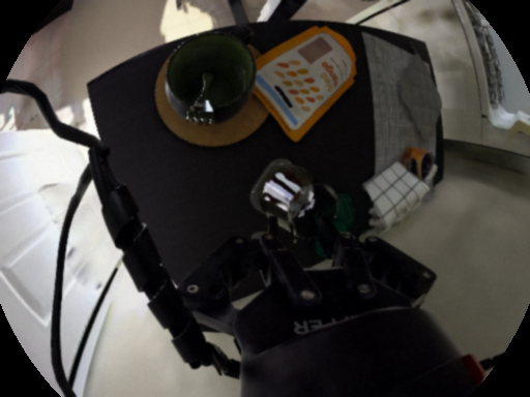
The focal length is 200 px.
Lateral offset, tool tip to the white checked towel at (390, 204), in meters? right: 0.236 m
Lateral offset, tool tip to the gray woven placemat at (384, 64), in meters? right: 0.252 m
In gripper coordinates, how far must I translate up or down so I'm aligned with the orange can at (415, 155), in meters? up: 0.062 m
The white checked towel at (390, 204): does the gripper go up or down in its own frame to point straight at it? down
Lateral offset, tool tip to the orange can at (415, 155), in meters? right: 0.339 m
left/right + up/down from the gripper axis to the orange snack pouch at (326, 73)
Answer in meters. right: 0.070 m, up: 0.187 m
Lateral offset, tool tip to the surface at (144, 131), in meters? left: 0.210 m
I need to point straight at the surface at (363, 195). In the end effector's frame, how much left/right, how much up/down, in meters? right: 0.193 m, down: 0.041 m
